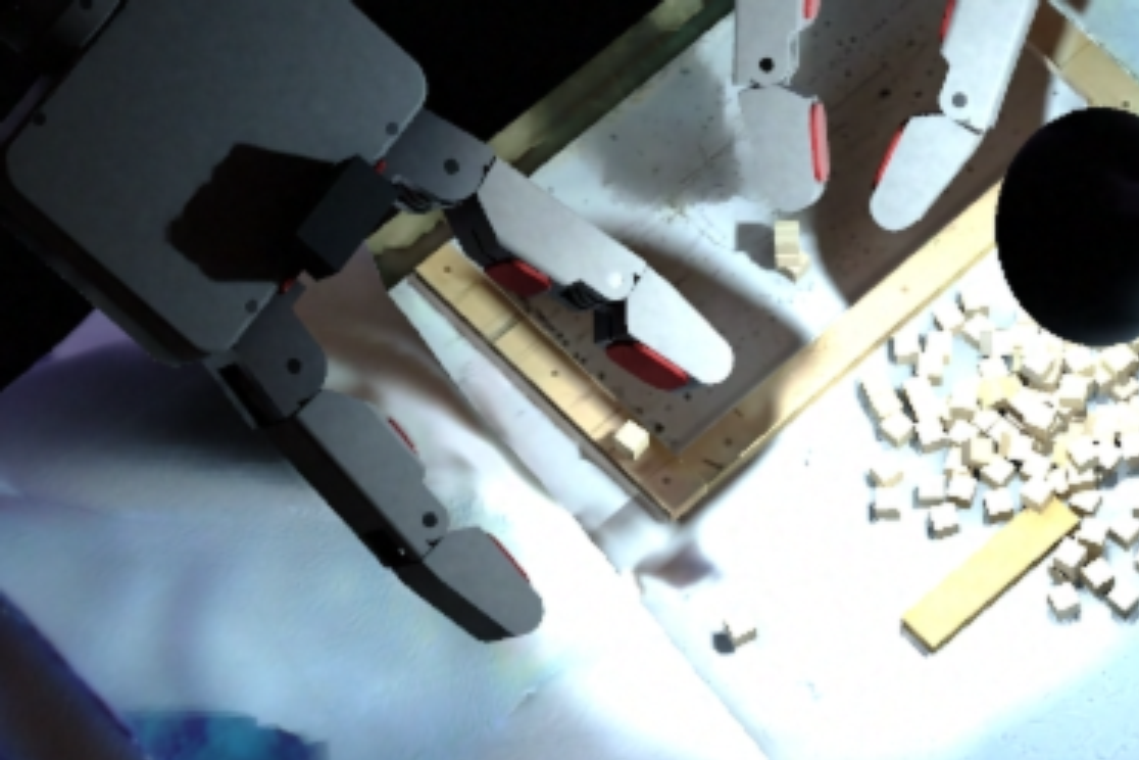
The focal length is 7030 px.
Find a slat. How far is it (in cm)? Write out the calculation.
Position in the image: (993, 571)
Edge pixels: (915, 637), (1064, 508)
Size in pixels = √((1064 − 915)² + (637 − 508)²) = 197 px
Actual size ≈ 8.1 cm
Distance from the camera = focal length × actual size / size in pixels = 7030 × 8.1 / 197 = 289.1 cm
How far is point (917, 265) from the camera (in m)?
2.838
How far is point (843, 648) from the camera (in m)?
2.774
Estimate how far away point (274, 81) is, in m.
2.623
